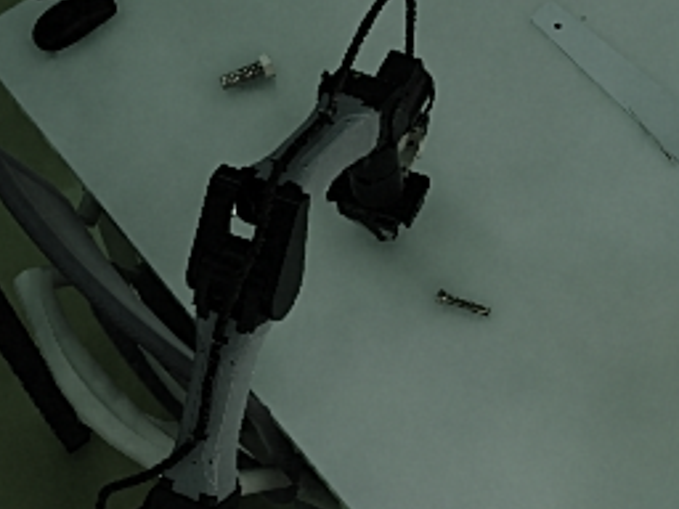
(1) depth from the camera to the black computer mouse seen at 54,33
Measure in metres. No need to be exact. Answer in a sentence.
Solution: The estimated depth of the black computer mouse seen at 54,33 from the camera is 2.1 metres.
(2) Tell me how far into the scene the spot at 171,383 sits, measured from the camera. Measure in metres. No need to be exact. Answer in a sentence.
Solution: From where the picture was taken, the spot at 171,383 is about 2.1 metres away.
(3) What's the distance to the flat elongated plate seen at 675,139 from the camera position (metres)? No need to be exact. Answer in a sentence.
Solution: The flat elongated plate seen at 675,139 appears at a camera distance of 2.0 metres.
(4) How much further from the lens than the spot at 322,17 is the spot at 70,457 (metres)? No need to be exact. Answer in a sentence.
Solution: Seen from the camera, the spot at 70,457 lies further off than the spot at 322,17 by about 0.6 metres.
